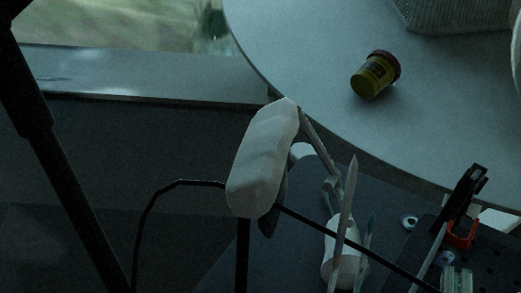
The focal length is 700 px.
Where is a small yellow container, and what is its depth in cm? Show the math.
Position in the image: (379, 61)
Endpoints: (356, 94), (393, 56)
Size in the image = sqrt((393 - 356)**2 + (94 - 56)**2) = 53 px
Real size ~ 6.7 cm
Depth = focal length * real size / size in the image = 700 * 6.7 / 53 = 88.5 cm
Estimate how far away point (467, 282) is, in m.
0.643
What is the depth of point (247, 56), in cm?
96.9
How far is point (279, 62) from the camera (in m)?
0.959
